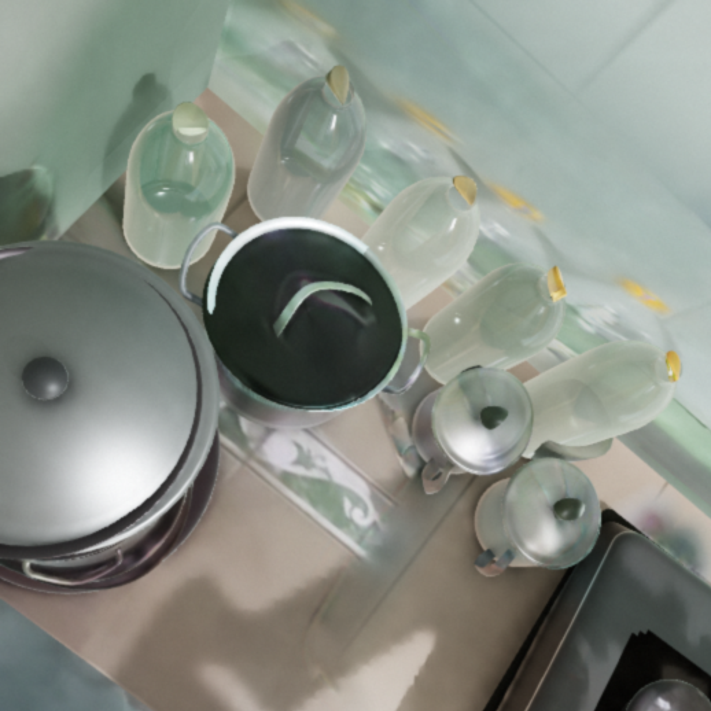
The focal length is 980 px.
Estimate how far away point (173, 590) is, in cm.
102.2
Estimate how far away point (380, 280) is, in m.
0.992
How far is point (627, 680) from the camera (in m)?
1.114
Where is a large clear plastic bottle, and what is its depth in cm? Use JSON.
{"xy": [321, 166], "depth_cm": 92.9}
